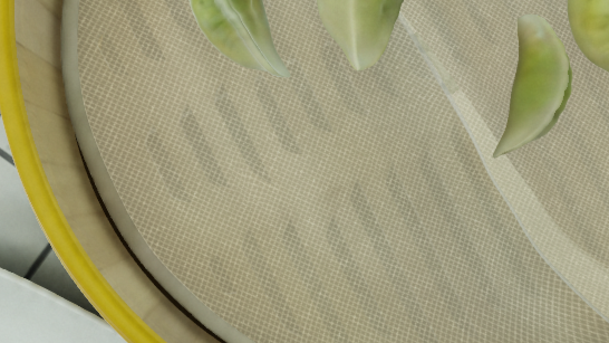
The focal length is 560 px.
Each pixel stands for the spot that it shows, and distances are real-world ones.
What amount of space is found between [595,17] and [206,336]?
0.171m

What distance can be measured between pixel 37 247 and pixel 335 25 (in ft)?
0.463

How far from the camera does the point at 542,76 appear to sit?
188mm

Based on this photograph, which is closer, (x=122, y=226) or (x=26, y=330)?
(x=122, y=226)

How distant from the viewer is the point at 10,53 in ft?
0.489

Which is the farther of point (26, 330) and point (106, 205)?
point (26, 330)

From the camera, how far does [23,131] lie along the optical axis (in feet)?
0.485

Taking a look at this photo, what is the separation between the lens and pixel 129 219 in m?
0.189

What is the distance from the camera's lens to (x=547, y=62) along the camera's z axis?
188mm

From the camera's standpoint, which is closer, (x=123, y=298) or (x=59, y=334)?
(x=123, y=298)

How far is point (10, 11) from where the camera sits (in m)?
0.151

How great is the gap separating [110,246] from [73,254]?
1.27 inches

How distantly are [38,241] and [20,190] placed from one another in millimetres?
21

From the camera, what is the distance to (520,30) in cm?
20.3

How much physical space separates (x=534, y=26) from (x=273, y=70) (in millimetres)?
93

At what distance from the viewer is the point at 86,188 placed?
7.33 inches

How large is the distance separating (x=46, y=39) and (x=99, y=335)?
0.344 feet

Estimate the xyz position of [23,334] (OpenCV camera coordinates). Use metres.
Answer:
(-0.104, 0.061, 0.208)

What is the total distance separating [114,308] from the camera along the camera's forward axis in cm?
14.7

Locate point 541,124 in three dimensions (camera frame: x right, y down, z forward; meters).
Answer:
(0.078, -0.015, 0.185)

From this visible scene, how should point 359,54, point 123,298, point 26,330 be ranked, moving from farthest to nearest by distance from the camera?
point 26,330
point 359,54
point 123,298

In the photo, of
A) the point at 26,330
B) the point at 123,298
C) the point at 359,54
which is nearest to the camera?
the point at 123,298

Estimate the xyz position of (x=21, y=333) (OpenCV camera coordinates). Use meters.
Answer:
(-0.105, 0.060, 0.207)
